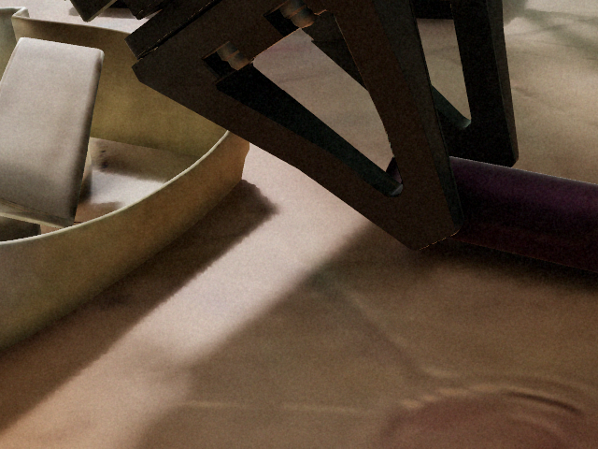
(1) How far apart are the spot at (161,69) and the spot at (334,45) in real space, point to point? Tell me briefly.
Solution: ~6.2 centimetres
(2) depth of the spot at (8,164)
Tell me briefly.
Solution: Depth: 28.1 centimetres.
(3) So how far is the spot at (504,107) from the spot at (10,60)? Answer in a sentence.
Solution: That's roughly 13.5 centimetres.
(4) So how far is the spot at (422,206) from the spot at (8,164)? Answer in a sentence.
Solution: I get 9.9 centimetres.
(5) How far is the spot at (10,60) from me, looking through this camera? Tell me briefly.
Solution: Somewhere near 32.4 centimetres.
